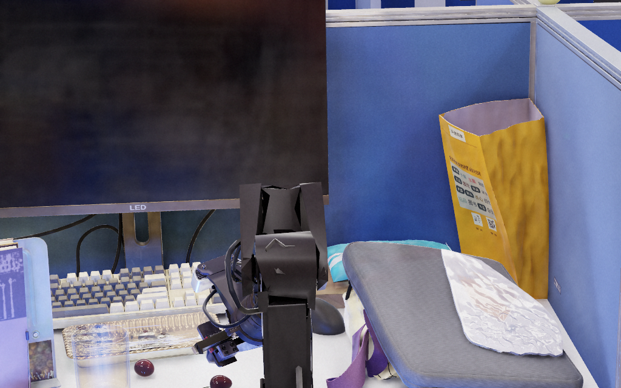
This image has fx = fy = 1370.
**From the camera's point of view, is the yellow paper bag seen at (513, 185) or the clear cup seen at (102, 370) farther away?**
the yellow paper bag

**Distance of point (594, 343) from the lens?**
approx. 192 cm

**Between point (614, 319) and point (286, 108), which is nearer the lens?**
point (614, 319)

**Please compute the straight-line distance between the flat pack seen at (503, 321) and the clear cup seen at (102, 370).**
approx. 57 cm

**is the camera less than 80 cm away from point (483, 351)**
no

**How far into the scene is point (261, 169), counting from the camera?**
approx. 217 cm

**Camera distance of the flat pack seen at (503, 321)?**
approx. 196 cm

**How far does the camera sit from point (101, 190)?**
approx. 216 cm

